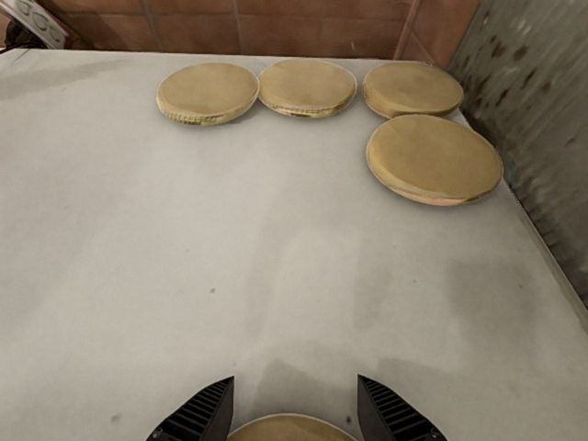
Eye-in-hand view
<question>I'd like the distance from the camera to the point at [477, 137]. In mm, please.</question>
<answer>287 millimetres.</answer>
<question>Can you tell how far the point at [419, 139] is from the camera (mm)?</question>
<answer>284 millimetres.</answer>
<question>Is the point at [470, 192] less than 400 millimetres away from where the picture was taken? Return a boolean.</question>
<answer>True</answer>
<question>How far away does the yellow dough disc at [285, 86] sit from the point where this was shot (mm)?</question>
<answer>348 millimetres.</answer>
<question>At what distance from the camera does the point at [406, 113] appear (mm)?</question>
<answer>318 millimetres.</answer>
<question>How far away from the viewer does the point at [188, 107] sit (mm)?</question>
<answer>310 millimetres.</answer>
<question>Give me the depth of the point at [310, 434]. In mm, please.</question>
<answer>136 millimetres.</answer>
